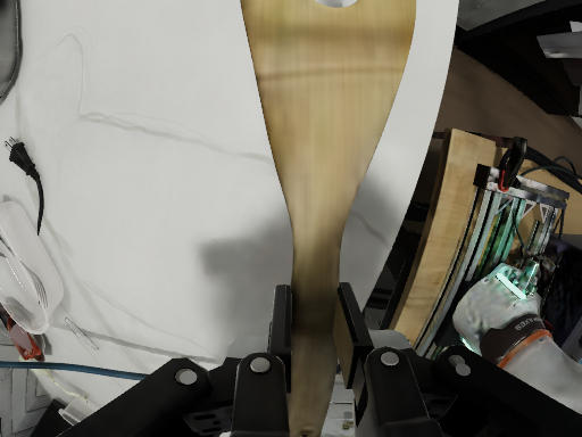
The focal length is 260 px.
Please report the left/right offset of the black power plug at (27, 167) from the gripper.
[a] 27.1 cm right [b] 27.1 cm left
b
Guess how far the black power plug at (27, 167) is from the lens.
[a] 15.7 cm [b] 5.4 cm [c] 9.2 cm
a
Please tell me how far I should go up or down in the gripper's own frame to center on the black power plug at (27, 167).
[a] 6.3 cm down [b] 6.3 cm up
b
